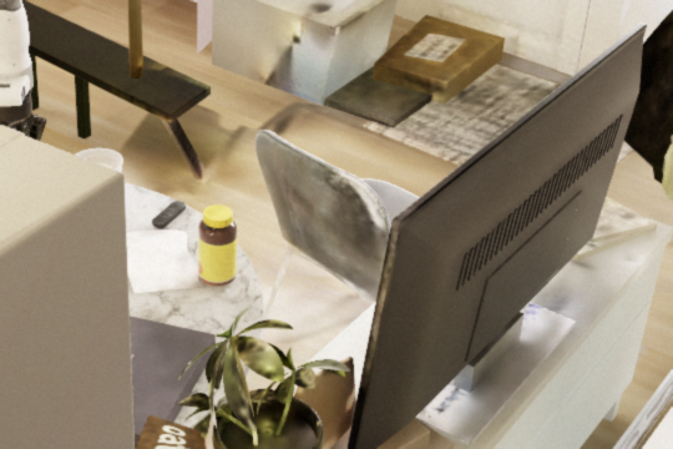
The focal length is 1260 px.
(1) Before the grasp: does the yellow capped jar at (223,257) fit within a 0.2 meters grip aperture? Return a boolean.
Solution: True
(2) How far is the yellow capped jar at (223,257) from me, looking through this camera? Roughly is fine. Answer in a sentence.
Solution: From the lens, the yellow capped jar at (223,257) is about 2.6 meters away.
(3) The plant pot at (268,430) to the white paper at (155,252), how far? Roughly is fine. Answer in a sentence.
Solution: Measured point to point, the plant pot at (268,430) and the white paper at (155,252) are 0.7 meters apart.
(4) What's the camera's distance to the white paper at (155,252)? Roughly is fine. Answer in a sentence.
Solution: Looking through the camera, the white paper at (155,252) is about 2.7 meters away.
(5) Compute the norm of the vector from the black remote at (165,215) to the yellow capped jar at (223,257). Roughly is fine. Answer in a sentence.
Solution: The distance from the black remote at (165,215) to the yellow capped jar at (223,257) is 0.3 meters.
(6) i need the depth for the black remote
Roughly is fine. Answer in a sentence.
Solution: From the viewpoint of this photo, the black remote is 2.8 meters away.
